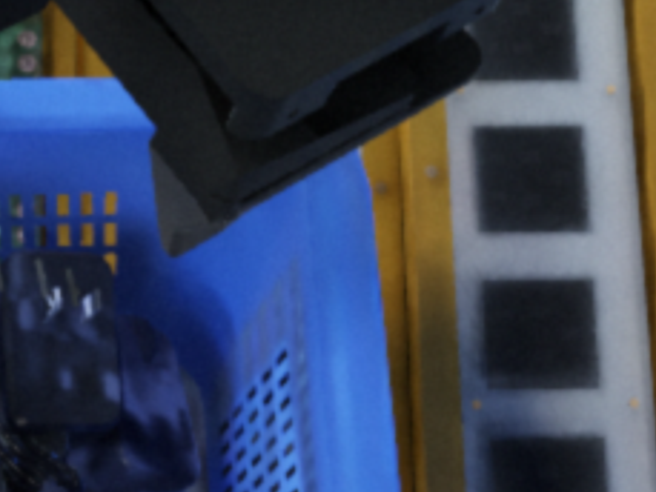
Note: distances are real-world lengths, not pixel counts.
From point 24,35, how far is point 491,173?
6.99 inches

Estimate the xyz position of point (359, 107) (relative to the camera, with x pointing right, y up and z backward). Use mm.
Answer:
(6, 25, -363)

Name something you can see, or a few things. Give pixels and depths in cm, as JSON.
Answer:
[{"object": "black power adapter", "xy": [64, 347], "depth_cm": 63.1}]

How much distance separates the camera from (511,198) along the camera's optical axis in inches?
28.74

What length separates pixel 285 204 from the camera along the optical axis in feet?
2.055

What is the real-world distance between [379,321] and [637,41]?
8.63 inches

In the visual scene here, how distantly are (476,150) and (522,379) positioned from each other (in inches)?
3.33

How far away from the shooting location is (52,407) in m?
0.623

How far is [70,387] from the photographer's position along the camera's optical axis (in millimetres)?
627

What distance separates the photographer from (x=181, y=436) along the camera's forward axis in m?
0.661

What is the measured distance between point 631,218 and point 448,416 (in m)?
0.099

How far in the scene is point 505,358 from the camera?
2.341 feet

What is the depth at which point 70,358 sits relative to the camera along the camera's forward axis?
0.631 m

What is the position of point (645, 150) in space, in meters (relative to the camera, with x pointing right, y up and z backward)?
(0.116, 0.035, -0.753)

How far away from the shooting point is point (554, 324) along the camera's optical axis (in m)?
0.719
